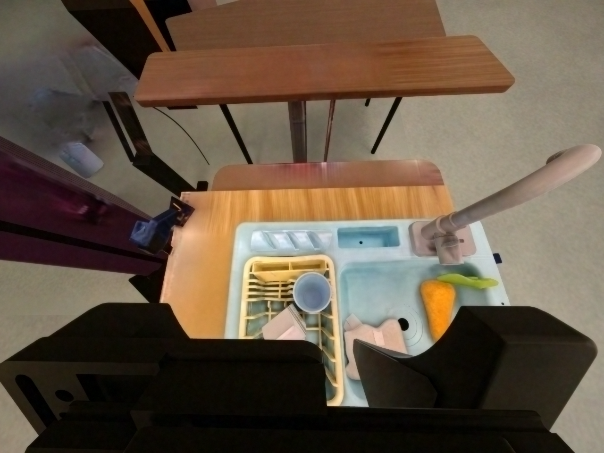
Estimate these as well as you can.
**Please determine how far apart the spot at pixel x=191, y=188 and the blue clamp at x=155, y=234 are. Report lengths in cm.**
83.8 centimetres

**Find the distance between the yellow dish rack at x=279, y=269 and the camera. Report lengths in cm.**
31.4 centimetres

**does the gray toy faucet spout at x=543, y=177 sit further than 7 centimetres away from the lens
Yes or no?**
yes

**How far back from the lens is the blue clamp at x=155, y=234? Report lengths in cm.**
32.2 centimetres

